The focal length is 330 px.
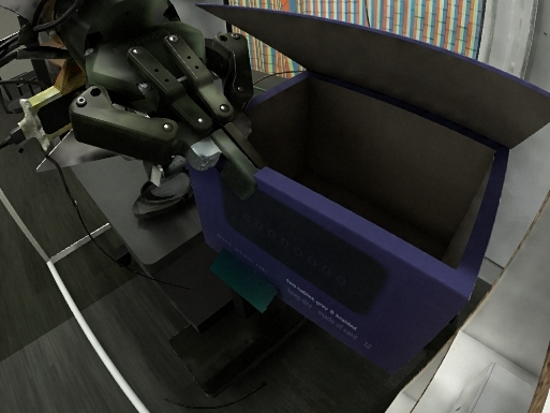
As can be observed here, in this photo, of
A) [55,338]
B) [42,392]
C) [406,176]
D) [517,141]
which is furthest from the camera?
[55,338]

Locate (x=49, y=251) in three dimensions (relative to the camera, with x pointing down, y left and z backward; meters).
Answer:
(0.276, 1.298, -1.578)

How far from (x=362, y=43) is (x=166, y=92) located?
100 mm

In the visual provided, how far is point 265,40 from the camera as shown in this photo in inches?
7.77

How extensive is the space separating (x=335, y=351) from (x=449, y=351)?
34.50 inches

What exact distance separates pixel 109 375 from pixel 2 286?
3.115 feet

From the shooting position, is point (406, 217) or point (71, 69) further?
point (406, 217)

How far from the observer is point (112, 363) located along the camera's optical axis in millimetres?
1098

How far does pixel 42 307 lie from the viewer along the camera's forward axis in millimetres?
1295

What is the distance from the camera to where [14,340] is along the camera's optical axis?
1134 millimetres

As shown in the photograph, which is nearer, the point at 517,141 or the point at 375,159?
the point at 517,141

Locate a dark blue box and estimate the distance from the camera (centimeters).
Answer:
(401, 261), 12.9 centimeters

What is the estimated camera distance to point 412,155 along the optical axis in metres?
0.234

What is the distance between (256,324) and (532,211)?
1261mm

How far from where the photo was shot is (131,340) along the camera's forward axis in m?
1.210

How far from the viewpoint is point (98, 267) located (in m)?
1.502

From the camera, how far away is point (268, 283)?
224mm

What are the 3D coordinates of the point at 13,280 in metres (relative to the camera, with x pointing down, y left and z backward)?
(0.441, 1.463, -1.403)
